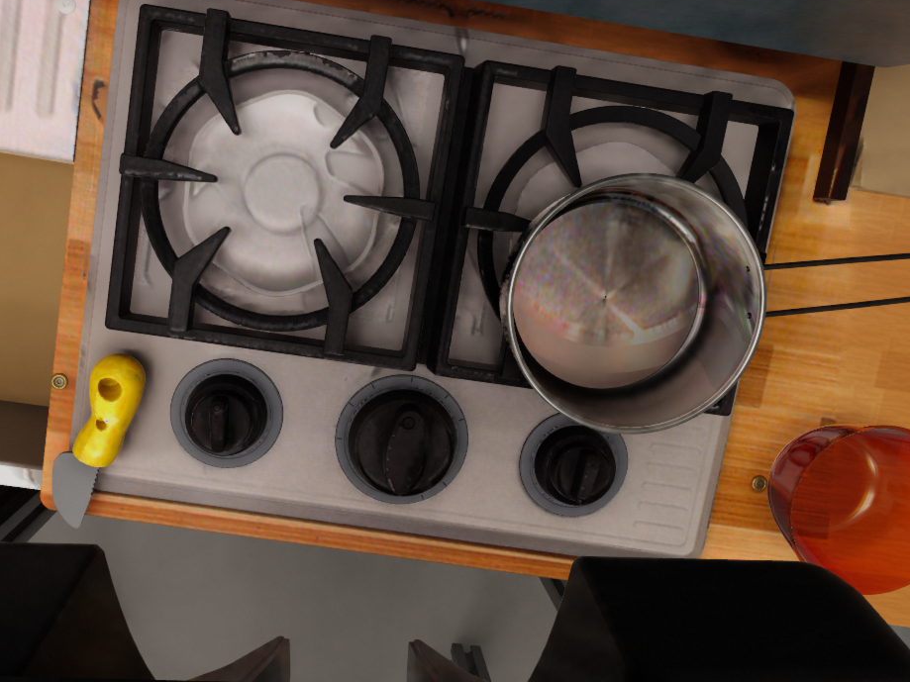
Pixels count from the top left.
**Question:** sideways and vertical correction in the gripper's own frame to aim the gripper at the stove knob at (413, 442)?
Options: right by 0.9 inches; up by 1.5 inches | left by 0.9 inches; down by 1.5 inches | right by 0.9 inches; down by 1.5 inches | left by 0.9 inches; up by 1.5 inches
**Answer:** right by 0.9 inches; down by 1.5 inches

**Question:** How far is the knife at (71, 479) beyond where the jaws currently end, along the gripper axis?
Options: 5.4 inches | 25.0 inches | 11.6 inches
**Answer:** 5.4 inches

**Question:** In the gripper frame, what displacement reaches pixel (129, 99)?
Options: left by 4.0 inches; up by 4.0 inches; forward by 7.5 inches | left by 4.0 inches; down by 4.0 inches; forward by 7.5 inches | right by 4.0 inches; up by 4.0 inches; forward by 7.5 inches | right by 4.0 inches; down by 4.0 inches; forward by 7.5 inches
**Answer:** left by 4.0 inches; up by 4.0 inches; forward by 7.5 inches

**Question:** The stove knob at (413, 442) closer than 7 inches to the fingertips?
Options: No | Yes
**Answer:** Yes

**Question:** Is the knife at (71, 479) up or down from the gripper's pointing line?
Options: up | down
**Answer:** down

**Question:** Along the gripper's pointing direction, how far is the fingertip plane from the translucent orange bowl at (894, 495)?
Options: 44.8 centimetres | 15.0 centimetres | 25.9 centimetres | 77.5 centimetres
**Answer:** 15.0 centimetres

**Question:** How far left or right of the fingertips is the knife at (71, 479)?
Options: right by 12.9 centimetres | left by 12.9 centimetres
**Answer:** left by 12.9 centimetres

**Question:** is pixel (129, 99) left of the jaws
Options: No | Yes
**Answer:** Yes

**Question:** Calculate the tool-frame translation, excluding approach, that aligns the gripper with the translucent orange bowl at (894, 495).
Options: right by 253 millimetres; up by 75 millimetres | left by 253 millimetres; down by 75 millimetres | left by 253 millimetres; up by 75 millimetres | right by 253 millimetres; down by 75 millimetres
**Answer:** right by 253 millimetres; down by 75 millimetres

